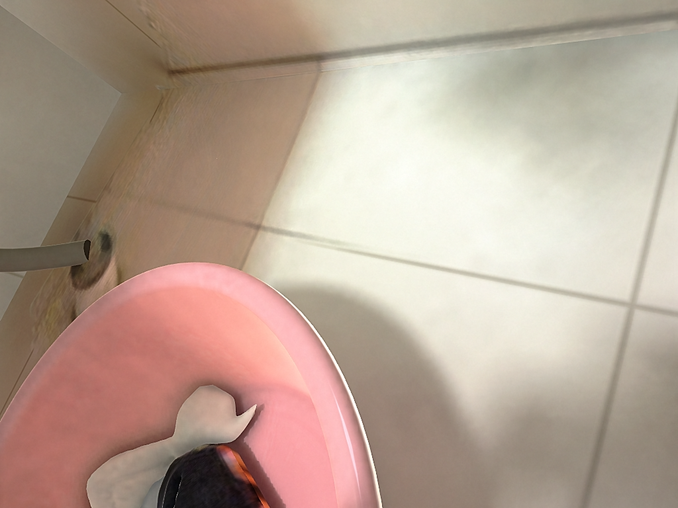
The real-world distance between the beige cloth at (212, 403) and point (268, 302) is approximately 15.6 cm.
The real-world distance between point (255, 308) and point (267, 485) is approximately 16.2 cm.
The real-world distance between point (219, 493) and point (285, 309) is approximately 15.5 cm.
